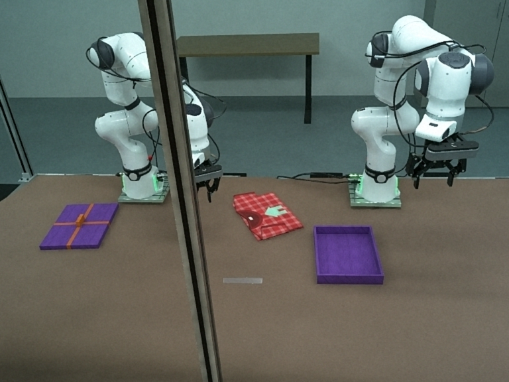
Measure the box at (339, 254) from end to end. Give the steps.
Physical span: about 22.1 cm
Opposite edges: (314, 254), (378, 254)
Span in the image = 378 - 314 = 64 px
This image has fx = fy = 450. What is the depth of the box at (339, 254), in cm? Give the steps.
Distance from the camera = focal length * physical span / span in the image = 450 * 22.1 / 64 = 155.4 cm
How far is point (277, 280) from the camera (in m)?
1.564
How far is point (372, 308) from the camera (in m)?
1.437
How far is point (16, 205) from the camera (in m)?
2.077
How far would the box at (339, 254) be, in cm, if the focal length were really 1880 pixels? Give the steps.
Distance from the camera = focal length * physical span / span in the image = 1880 * 22.1 / 64 = 649.2 cm
